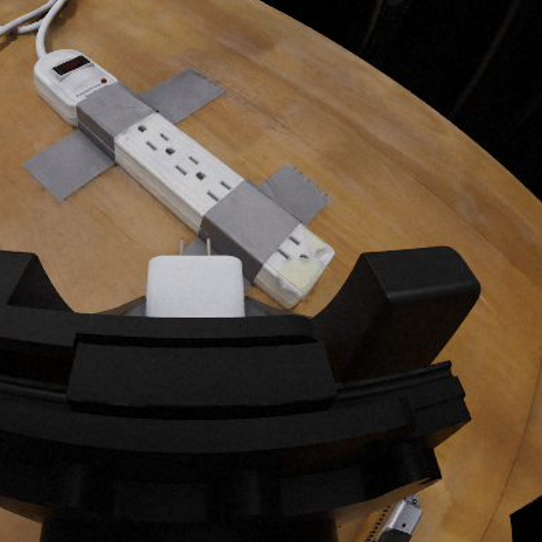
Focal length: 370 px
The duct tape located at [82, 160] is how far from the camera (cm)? Approx. 23.6 centimetres
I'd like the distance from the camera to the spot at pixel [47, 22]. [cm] Approx. 25.8 centimetres
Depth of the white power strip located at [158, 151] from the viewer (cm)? Approx. 22.9 centimetres
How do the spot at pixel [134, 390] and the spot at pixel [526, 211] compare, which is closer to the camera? The spot at pixel [134, 390]
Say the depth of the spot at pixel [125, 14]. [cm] Approx. 33.0 centimetres
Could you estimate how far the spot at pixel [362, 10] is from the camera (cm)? Approx. 40.4 centimetres
